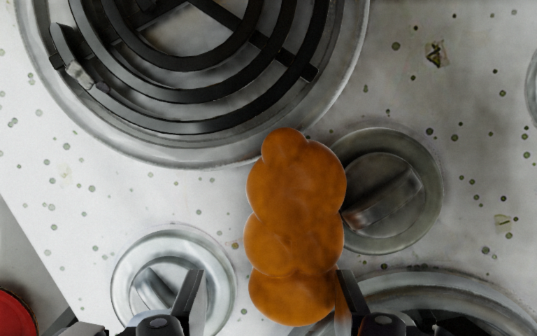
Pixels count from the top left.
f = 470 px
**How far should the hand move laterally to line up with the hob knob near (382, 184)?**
4.4 centimetres to the right

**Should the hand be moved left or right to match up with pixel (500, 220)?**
right

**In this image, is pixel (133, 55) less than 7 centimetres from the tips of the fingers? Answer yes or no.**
no

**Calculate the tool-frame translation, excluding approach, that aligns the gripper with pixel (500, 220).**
9.6 centimetres to the right, then 2.2 centimetres up

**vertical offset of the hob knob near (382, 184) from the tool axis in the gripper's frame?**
4.0 centimetres up

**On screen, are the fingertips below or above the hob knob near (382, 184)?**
below

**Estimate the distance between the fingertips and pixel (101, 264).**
7.7 centimetres

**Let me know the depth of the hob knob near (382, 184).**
18.2 centimetres

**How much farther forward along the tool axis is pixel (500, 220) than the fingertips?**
2.2 centimetres

